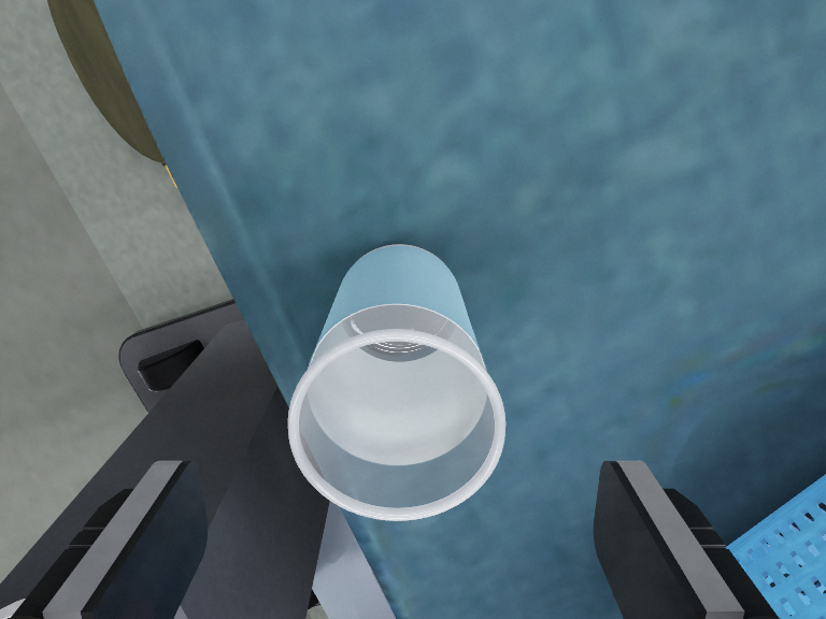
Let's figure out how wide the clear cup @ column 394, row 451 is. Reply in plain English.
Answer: I'd put it at 5.1 centimetres.
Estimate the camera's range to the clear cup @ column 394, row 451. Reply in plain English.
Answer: Roughly 17.3 centimetres from the viewpoint.
